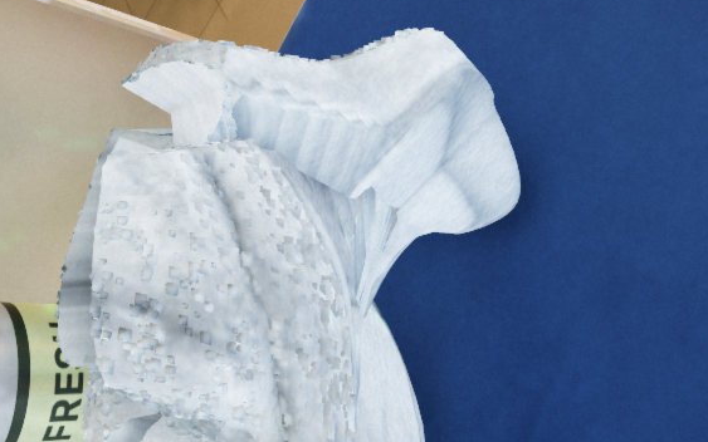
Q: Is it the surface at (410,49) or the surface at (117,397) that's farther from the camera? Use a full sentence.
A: Of the surface at (410,49) and the surface at (117,397), the camera is farther from the surface at (410,49).
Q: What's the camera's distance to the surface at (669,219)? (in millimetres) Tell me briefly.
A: The camera depth at the surface at (669,219) is 211 mm.
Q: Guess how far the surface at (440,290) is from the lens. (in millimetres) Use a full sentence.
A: From where the picture was taken, the surface at (440,290) is about 261 mm away.
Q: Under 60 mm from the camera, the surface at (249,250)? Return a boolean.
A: false
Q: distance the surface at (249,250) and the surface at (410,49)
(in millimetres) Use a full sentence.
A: A string stretched from the surface at (249,250) to the surface at (410,49) would measure 69 mm.
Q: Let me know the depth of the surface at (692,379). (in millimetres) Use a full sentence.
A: The distance between the lens and the surface at (692,379) is 201 mm.
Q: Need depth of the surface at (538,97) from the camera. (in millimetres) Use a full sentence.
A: The estimated depth of the surface at (538,97) from the camera is 244 mm.
